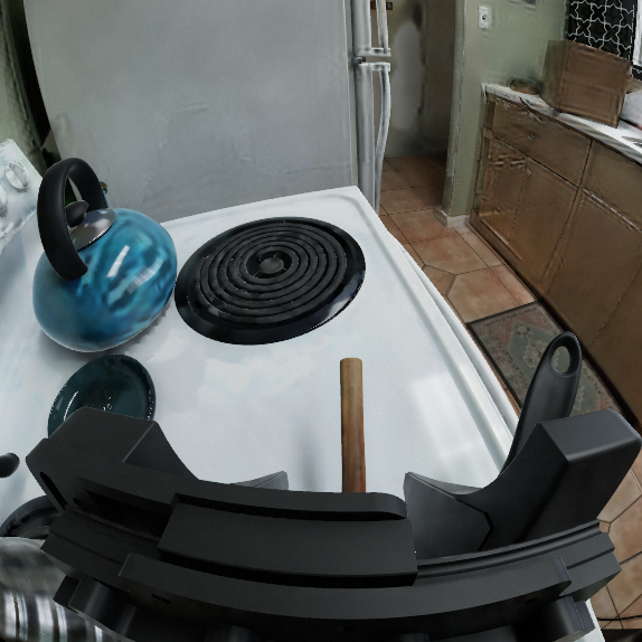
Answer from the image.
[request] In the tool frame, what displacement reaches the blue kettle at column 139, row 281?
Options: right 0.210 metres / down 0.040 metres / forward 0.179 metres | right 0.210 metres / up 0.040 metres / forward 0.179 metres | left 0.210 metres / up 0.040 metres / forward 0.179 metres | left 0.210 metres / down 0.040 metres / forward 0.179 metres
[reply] left 0.210 metres / up 0.040 metres / forward 0.179 metres
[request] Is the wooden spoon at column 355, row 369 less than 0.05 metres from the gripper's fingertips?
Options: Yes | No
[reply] No
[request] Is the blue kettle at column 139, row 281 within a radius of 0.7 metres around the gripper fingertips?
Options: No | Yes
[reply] Yes
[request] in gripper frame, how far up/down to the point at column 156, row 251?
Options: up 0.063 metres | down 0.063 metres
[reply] up 0.063 metres
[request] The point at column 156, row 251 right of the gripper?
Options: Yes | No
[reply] No
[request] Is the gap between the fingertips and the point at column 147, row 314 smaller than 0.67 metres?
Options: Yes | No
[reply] Yes
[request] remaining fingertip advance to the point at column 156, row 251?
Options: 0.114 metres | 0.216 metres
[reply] 0.216 metres
